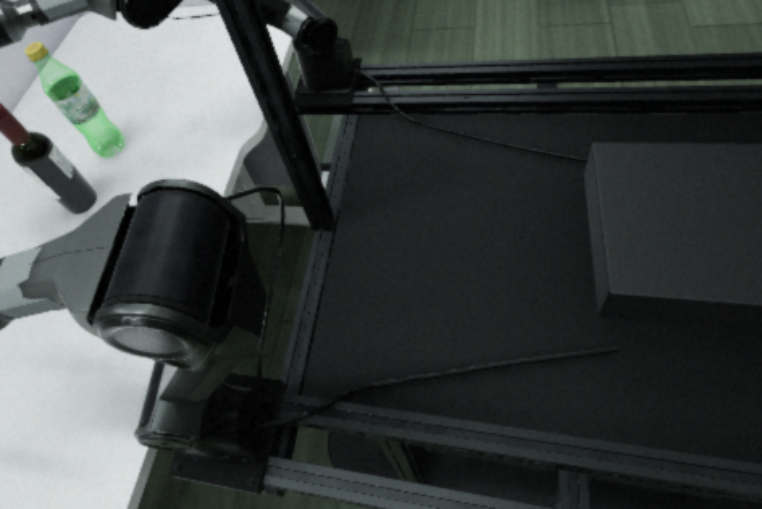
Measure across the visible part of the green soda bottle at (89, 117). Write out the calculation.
True span ≈ 21.5 cm
Opposite edges: (41, 60), (118, 151)
Span in the image = √((118 − 41)² + (151 − 60)²) = 119 px
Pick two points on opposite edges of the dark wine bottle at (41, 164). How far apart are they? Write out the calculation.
True span ≈ 6.2 cm
Opposite edges: (30, 176), (58, 148)
Span in the image = √((58 − 30)² + (176 − 148)²) = 40 px
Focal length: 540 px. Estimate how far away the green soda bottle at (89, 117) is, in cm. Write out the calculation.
Depth = focal length × true span ÷ span in the image = 540 × 21.5 ÷ 119 = 97.6 cm
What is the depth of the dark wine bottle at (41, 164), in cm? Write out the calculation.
Depth = focal length × true span ÷ span in the image = 540 × 6.2 ÷ 40 = 83.7 cm
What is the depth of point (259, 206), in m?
1.745
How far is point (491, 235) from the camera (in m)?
0.770
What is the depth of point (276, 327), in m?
1.557
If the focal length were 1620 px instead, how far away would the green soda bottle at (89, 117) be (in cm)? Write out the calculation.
Depth = focal length × true span ÷ span in the image = 1620 × 21.5 ÷ 119 = 292.7 cm
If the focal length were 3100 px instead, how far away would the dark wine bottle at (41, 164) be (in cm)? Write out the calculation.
Depth = focal length × true span ÷ span in the image = 3100 × 6.2 ÷ 40 = 480.5 cm
